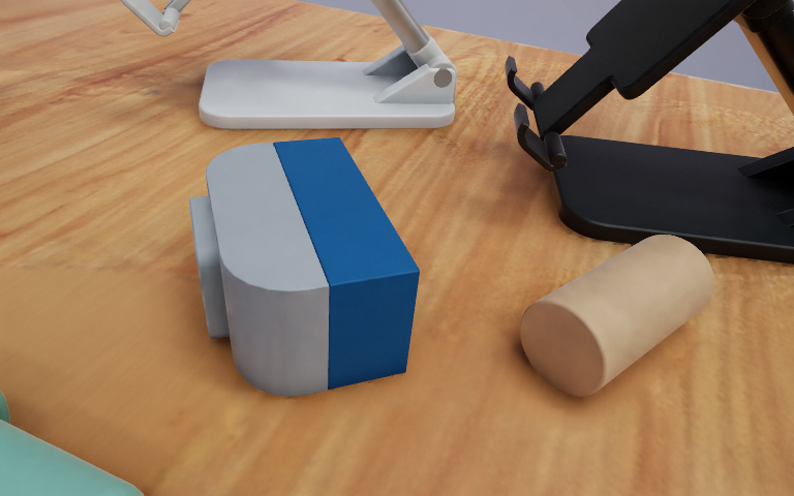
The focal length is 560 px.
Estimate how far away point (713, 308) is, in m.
0.163
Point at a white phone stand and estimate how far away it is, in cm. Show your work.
Position in the image: (265, 85)
Opposite edges: (210, 64), (453, 64)
Size in the image = 453 − 210 = 243 px
Physical size ≈ 11.9 cm
Distance = focal length × physical size ÷ size in the image = 560 × 11.9 ÷ 243 = 27.4 cm
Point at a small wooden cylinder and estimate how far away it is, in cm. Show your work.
Position in the image: (660, 282)
Opposite edges: (588, 270), (648, 351)
Size in the image = √((648 − 588)² + (351 − 270)²) = 101 px
Physical size ≈ 2.3 cm
Distance = focal length × physical size ÷ size in the image = 560 × 2.3 ÷ 101 = 12.8 cm
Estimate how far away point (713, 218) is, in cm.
19.1
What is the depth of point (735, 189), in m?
0.210
